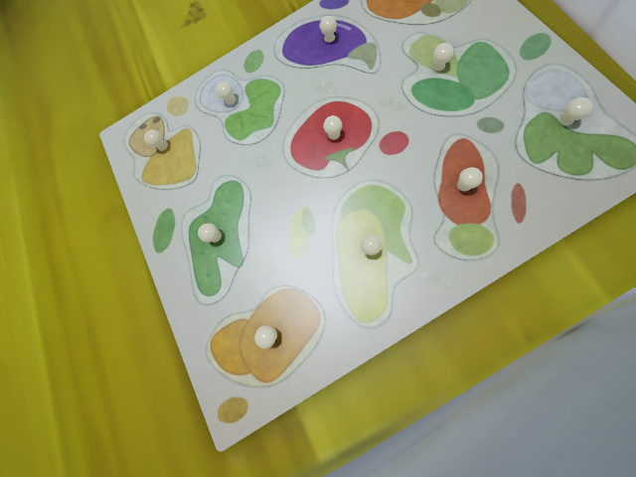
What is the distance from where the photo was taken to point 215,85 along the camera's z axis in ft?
0.656

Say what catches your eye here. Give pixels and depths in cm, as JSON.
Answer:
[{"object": "white vegetable peg puzzle", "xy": [274, 248], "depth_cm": 16.6}]

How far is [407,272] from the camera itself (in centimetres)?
15.2

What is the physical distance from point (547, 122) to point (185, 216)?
0.742ft

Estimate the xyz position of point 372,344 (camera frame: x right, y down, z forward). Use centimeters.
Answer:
(2.9, 5.6, 14.6)

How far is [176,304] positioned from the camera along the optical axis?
0.548 ft

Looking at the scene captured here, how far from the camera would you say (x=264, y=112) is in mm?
189

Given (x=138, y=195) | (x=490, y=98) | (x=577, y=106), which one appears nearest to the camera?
(x=577, y=106)

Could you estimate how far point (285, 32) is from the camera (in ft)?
0.662

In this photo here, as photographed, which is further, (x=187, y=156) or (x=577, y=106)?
(x=187, y=156)

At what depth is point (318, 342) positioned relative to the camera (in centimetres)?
15.1

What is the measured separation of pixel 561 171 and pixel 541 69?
0.067 metres

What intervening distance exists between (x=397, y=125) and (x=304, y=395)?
166mm

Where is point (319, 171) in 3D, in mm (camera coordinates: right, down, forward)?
(1, -42, 173)

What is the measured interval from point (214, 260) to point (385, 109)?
0.144 meters

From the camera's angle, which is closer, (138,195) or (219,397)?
(219,397)

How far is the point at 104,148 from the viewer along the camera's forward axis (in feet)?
0.663

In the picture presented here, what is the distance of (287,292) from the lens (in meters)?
0.159
